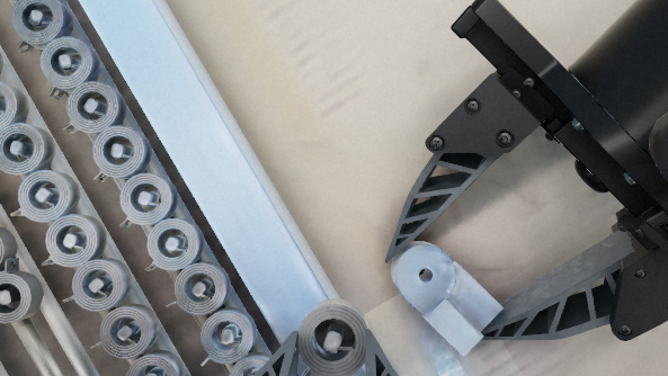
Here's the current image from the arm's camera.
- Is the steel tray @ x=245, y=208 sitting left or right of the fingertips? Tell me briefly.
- The steel tray @ x=245, y=208? left.
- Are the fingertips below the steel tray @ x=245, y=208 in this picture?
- Yes.
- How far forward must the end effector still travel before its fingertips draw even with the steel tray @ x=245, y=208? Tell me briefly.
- Around 5.8 cm forward.
